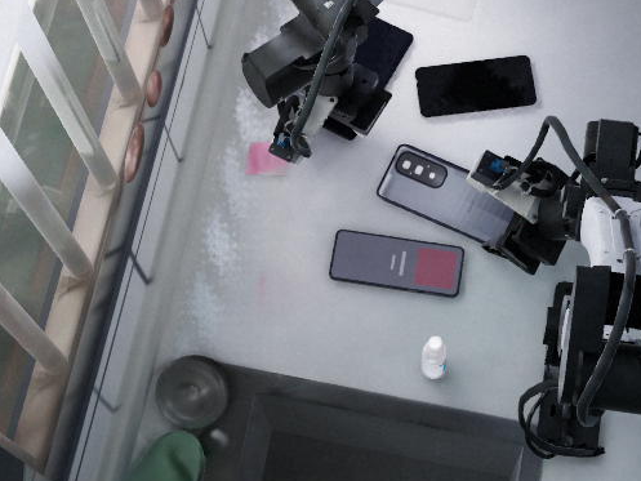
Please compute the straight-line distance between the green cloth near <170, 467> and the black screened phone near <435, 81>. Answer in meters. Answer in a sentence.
Taking depth into account, the green cloth near <170, 467> and the black screened phone near <435, 81> are 0.57 m apart.
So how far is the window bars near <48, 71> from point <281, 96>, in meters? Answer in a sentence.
The real-world distance between the window bars near <48, 71> and point <281, 96> is approximately 0.36 m.
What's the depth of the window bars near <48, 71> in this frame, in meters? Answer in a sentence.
The distance from the camera to the window bars near <48, 71> is 1.22 m.
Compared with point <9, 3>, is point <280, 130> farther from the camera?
Yes.
